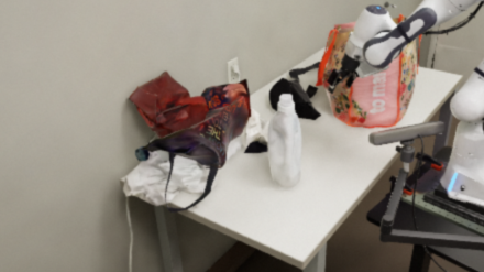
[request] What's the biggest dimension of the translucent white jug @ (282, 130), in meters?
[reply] Approximately 0.28 metres
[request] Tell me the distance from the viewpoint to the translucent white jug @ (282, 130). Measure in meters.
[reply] Approximately 1.68 metres
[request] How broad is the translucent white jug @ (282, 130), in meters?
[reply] Approximately 0.12 metres
